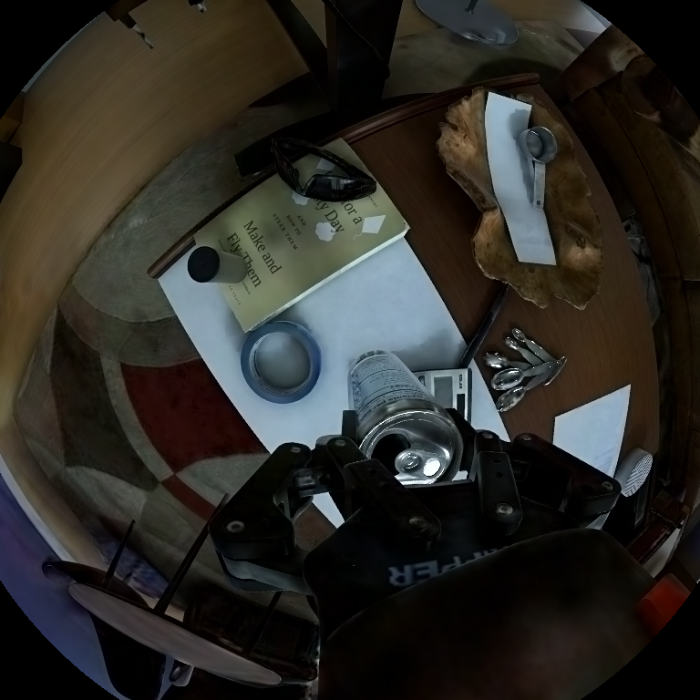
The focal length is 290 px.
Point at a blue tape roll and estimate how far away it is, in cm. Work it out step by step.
Location: (246, 352)
Edges: (281, 320), (281, 403)
Size in pixels = 403 - 320 = 83 px
True size ≈ 9.6 cm
Depth = focal length * true size / size in pixels = 290 * 9.6 / 83 = 33.5 cm
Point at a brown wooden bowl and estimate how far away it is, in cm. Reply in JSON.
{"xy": [576, 243], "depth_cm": 27.7}
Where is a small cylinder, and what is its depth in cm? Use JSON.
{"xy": [211, 267], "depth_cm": 21.4}
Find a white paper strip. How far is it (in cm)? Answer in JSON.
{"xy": [509, 186], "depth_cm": 29.7}
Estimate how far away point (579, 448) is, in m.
0.379
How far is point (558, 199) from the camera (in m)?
0.292
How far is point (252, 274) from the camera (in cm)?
29.4
